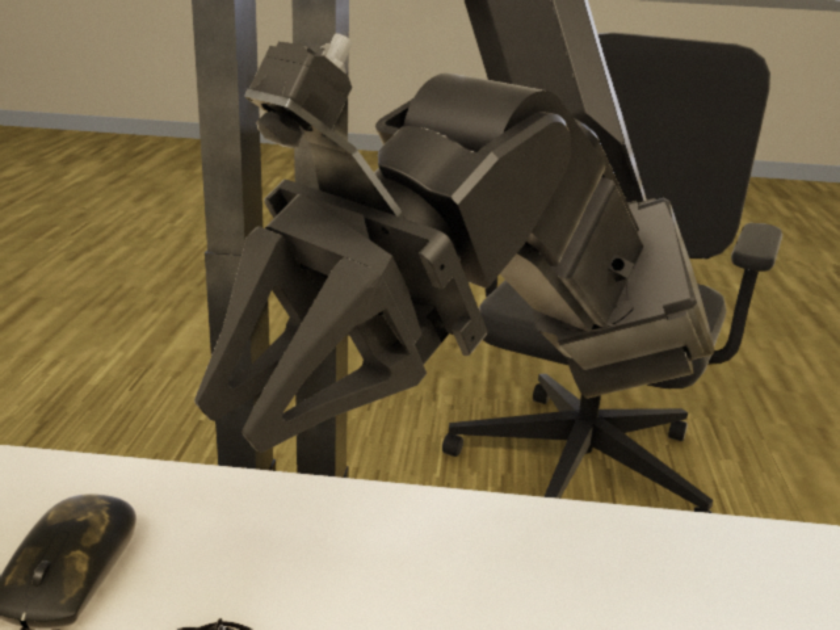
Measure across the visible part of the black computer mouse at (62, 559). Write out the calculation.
True size ≈ 5.9 cm
Endpoints: (26, 535), (100, 585)
Size in the image = √((100 − 26)² + (585 − 535)²) = 89 px
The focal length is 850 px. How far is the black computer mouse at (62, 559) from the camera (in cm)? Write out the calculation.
Depth = focal length × true size / size in the image = 850 × 5.9 / 89 = 56.3 cm
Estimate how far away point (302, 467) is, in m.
0.988
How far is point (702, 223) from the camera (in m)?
2.023
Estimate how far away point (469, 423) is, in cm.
210.5
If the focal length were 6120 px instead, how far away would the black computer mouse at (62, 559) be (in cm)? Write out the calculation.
Depth = focal length × true size / size in the image = 6120 × 5.9 / 89 = 405.7 cm
